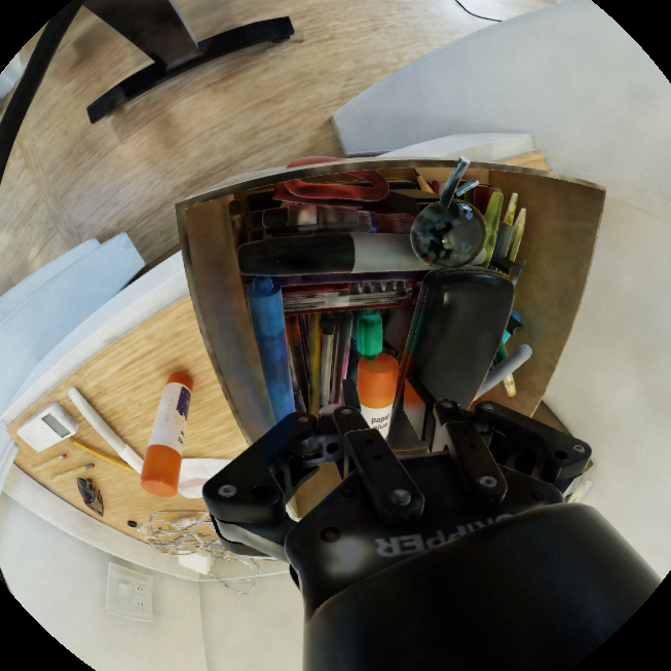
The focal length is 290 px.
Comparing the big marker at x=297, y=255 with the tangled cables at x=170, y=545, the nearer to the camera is the big marker.
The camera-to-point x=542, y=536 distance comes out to three centimetres.
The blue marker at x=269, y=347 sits fourteen centimetres from the camera.
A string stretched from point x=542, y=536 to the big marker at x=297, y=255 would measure twelve centimetres.
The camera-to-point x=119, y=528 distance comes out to thirty-nine centimetres.
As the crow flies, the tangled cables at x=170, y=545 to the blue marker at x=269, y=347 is forty-five centimetres.
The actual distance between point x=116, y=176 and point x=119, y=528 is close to ninety-eight centimetres.
